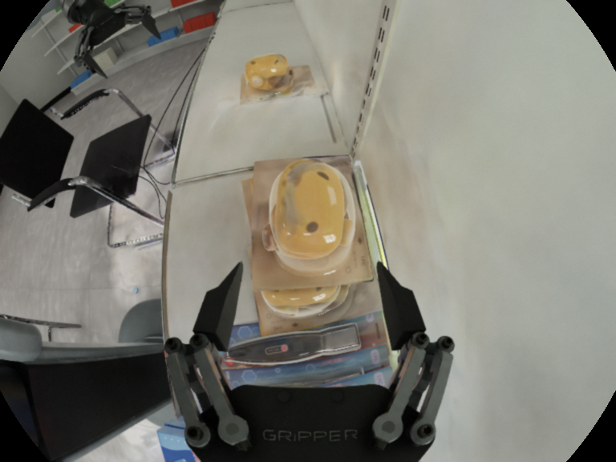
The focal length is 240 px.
Where along the depth axis is the chair @ (x=53, y=140), counting from the camera? [millimeters] Reply in plain English. -> The distance from the camera to the chair @ (x=53, y=140) comes out to 603 millimetres.
What's the camera's distance to the yellow toy pack @ (x=306, y=206)? [millimeters] Reply in plain English. -> The yellow toy pack @ (x=306, y=206) is at a depth of 188 millimetres.
Is the tool pack @ (x=299, y=348) nearer to the camera than the spot at (x=385, y=427), or the other way round? Reply in plain English. -> Of the spot at (x=385, y=427) and the tool pack @ (x=299, y=348), the camera is closer to the spot at (x=385, y=427).
